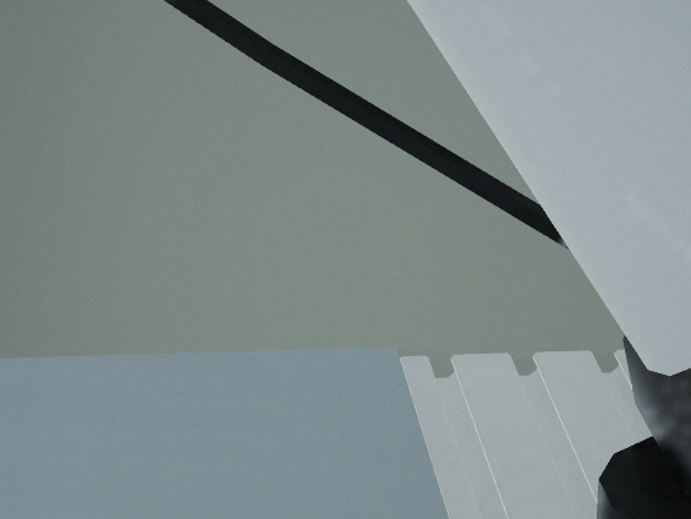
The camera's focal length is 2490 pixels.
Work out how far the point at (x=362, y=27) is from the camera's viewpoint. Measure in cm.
85.6

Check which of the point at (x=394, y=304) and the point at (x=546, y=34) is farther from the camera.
point at (x=394, y=304)

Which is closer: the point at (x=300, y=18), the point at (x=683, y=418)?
point at (x=683, y=418)

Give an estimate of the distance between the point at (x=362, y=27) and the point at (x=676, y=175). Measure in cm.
33.5

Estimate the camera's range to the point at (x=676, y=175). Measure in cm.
53.3

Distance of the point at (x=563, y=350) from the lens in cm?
90.5

